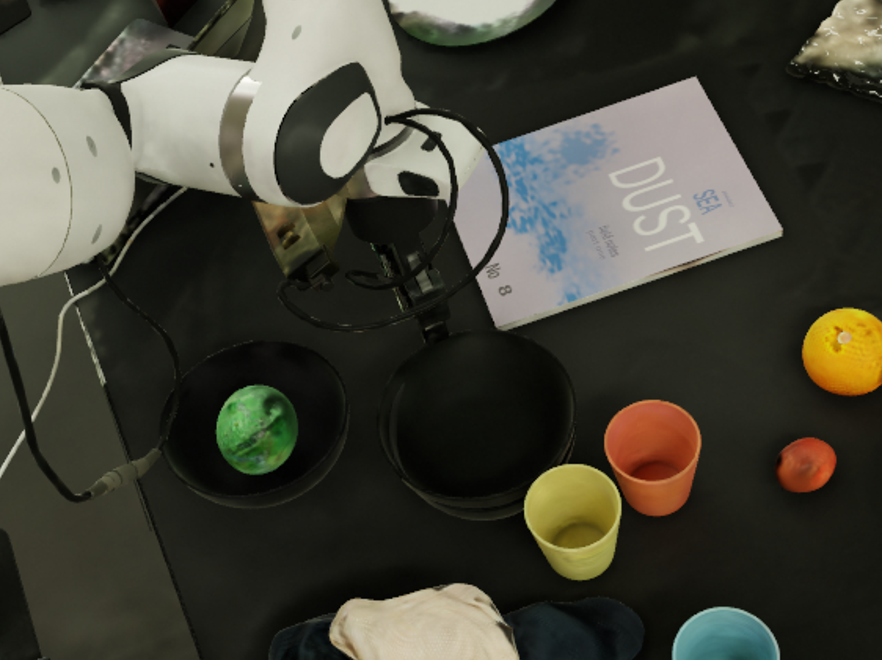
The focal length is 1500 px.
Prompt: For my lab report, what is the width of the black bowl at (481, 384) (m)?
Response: 0.17 meters

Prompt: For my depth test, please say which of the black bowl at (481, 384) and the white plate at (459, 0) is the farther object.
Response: The white plate

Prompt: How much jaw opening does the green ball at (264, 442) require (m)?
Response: 0.07 meters

